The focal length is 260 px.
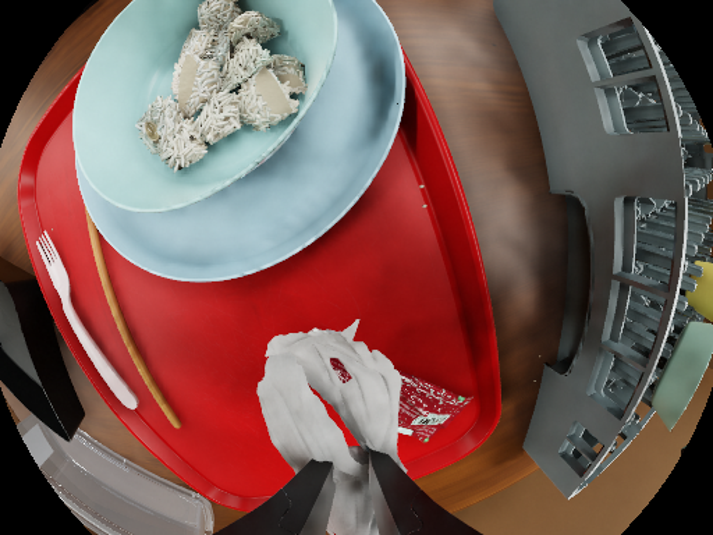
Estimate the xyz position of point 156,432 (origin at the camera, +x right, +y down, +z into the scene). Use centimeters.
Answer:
(-17.9, 14.8, 14.9)

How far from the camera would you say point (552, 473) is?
0.531ft

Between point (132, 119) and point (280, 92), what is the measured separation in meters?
0.085

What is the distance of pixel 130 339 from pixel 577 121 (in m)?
0.318

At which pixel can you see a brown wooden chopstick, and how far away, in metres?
[93, 237], 0.102 metres

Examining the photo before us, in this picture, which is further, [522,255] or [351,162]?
[522,255]

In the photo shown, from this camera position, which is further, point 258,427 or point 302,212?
point 258,427

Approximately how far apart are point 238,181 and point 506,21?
0.212 m

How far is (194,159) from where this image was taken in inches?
3.90

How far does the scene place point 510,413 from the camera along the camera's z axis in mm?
196

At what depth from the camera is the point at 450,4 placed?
0.102m

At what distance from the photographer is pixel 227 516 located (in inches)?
7.94

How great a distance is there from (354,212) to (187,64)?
11.5 centimetres

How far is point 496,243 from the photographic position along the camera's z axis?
147mm

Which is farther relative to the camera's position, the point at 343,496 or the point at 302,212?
the point at 302,212

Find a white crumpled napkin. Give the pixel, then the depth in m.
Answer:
(361, 411), 0.081 m

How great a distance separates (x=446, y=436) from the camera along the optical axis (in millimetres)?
182

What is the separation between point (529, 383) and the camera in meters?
0.189

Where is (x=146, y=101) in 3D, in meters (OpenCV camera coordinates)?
(-0.115, -0.091, 0.088)
